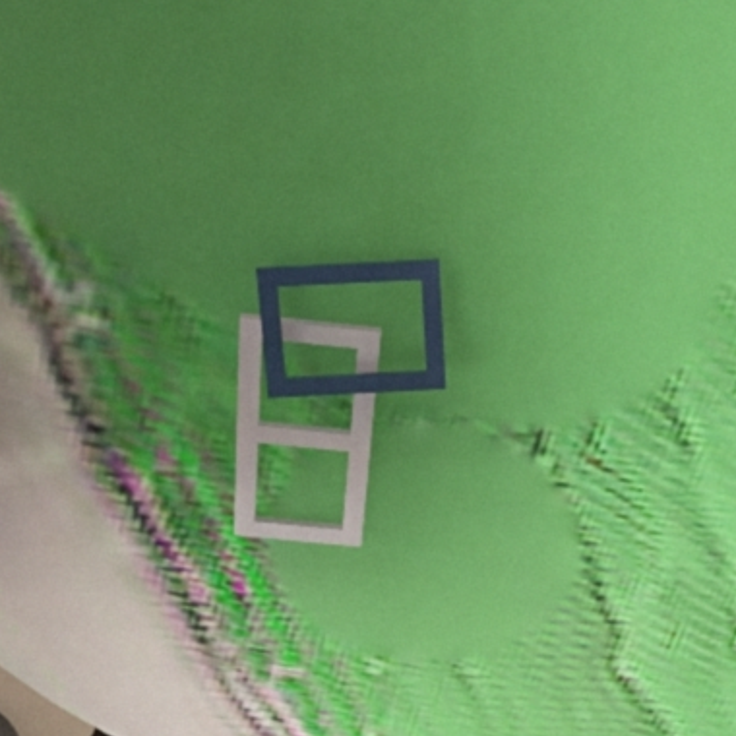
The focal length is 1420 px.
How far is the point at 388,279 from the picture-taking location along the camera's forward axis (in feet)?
0.488

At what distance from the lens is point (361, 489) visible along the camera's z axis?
164 millimetres

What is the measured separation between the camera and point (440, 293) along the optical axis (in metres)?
0.149

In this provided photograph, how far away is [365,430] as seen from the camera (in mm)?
160

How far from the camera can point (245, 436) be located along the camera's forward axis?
16.2 cm

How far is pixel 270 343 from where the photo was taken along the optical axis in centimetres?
15.1

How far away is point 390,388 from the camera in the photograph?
0.152m

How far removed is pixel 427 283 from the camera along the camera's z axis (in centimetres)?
14.9
